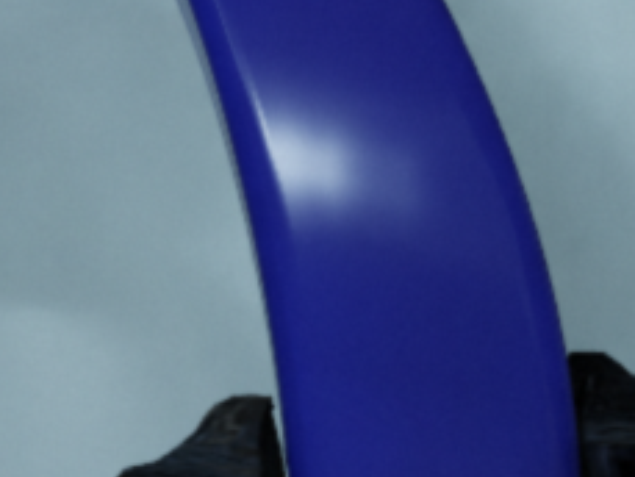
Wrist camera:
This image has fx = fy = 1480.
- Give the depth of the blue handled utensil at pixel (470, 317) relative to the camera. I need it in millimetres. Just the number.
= 132
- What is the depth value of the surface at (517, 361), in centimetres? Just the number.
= 13.1
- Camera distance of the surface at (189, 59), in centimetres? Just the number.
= 25.1
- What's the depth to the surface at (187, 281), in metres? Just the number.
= 0.234
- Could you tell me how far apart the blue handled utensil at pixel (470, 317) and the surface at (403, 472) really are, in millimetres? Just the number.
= 15
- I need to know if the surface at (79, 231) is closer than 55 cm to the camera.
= Yep
